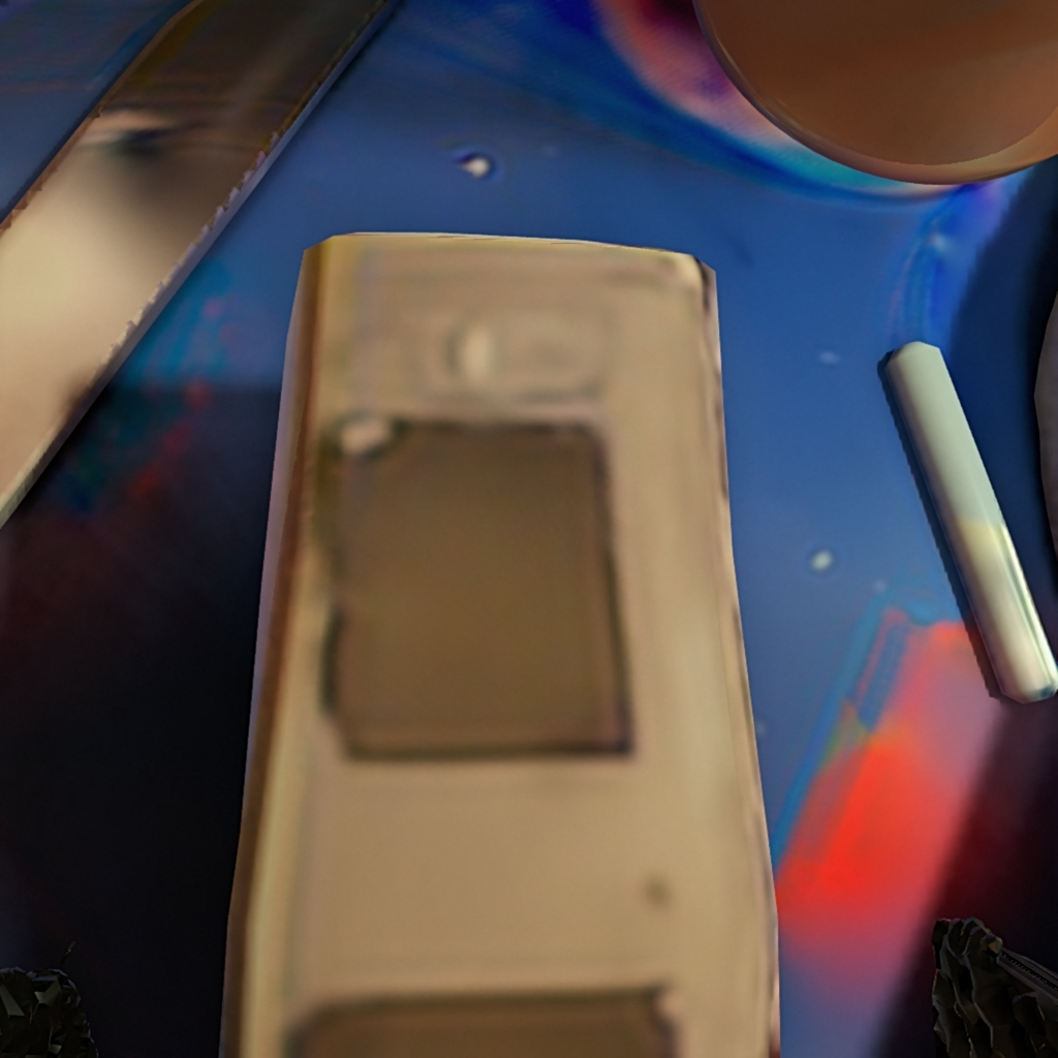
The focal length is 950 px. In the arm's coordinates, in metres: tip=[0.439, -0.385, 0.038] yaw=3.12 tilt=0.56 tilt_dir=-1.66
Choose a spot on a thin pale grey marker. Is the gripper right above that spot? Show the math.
Thin pale grey marker: pixel (1020, 654)
Going straight down, the gripper lands at: (492, 928)
Error right in the picture ~ 0.086 m
Error up in the picture ~ 0.037 m
Picture right, in the arm's axes = (cos(yaw), sin(yaw)) = (cos(3.12), sin(3.12)) = (-1.000, 0.022)
Picture up, in the arm's axes = (-sin(yaw), cos(yaw)) = (-0.022, -1.000)
Move = error right * picture right + error up * picture up = 0.086 * (-1.000, 0.022) + 0.037 * (-0.022, -1.000) = (-0.087, -0.035) m
New position = tip + move = (0.439, -0.385) + (-0.087, -0.035) = (0.352, -0.420) m
Distance to move = sqrt((-0.087)**2 + (-0.035)**2) = 0.094 m
Lined up (within 0.02 m)? 0.094 >= 0.02, so no
